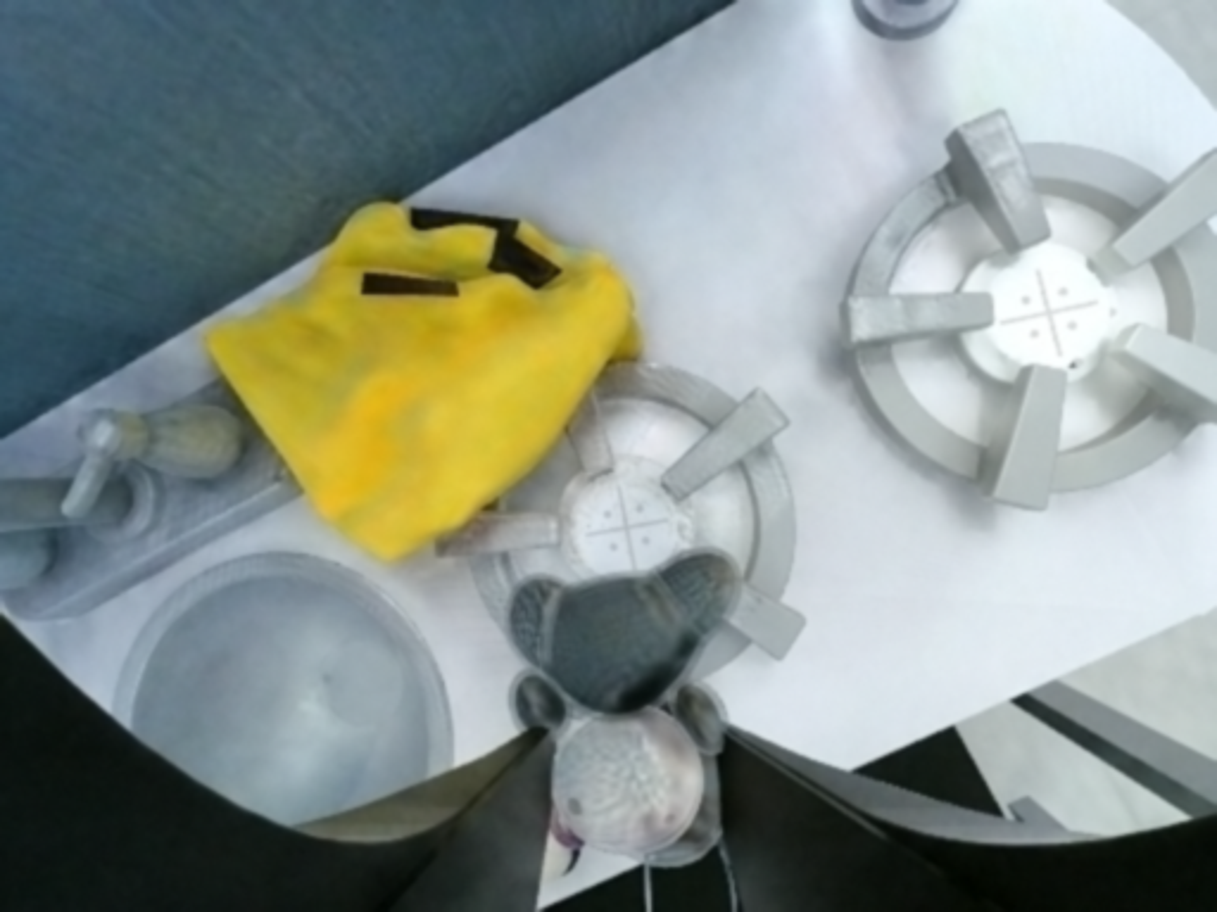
(1) Any idea how wide the yellow cloth is? Round it. Spell it out.
Solution: fourteen centimetres
(2) Please estimate how far the tap handle at pixel (219, 447) lies from the yellow cloth at pixel (436, 324). Round it. Spell it out.
Solution: ten centimetres
